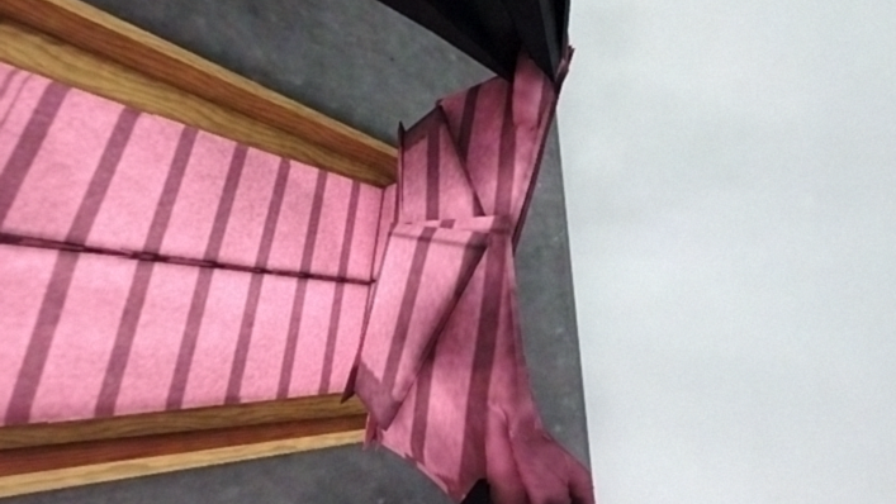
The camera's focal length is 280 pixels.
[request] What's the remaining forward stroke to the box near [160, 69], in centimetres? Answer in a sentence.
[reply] Moving straight along its axis, the tool tip reaches the level of the box near [160, 69] after 8.8 centimetres.
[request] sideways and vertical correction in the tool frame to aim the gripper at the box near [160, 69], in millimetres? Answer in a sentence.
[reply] Aligning the claw with the box near [160, 69] in the end effector's frame takes 206 millimetres left and 187 millimetres up.
